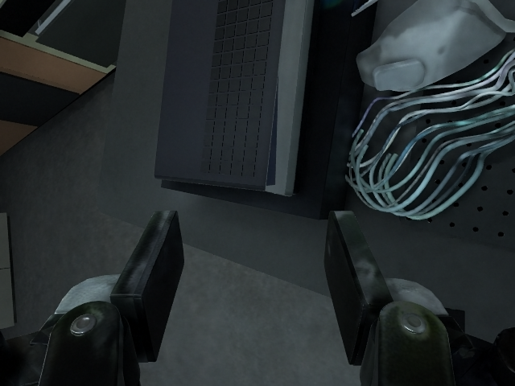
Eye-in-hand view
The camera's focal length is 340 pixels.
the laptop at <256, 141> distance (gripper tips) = 34 cm
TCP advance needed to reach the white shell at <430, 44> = 32 cm
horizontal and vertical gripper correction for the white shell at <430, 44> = right 19 cm and up 2 cm
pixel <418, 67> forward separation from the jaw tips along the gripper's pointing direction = 32 cm
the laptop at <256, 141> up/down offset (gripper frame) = down 9 cm
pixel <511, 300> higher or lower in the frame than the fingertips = lower
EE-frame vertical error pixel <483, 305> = down 26 cm
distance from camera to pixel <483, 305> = 42 cm
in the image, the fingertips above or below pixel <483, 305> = above
